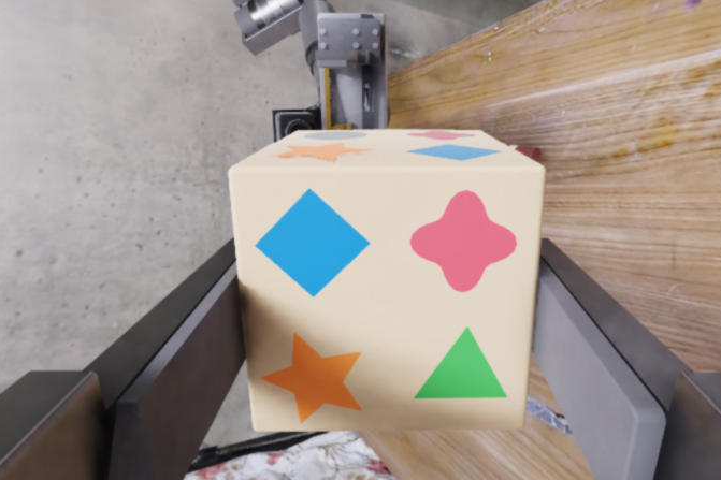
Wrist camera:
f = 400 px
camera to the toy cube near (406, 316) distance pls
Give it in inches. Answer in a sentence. The toy cube near (406, 316) is at a depth of 2.6 in.
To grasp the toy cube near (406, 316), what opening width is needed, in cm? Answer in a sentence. A gripper closing on the toy cube near (406, 316) needs an opening of about 4.8 cm.
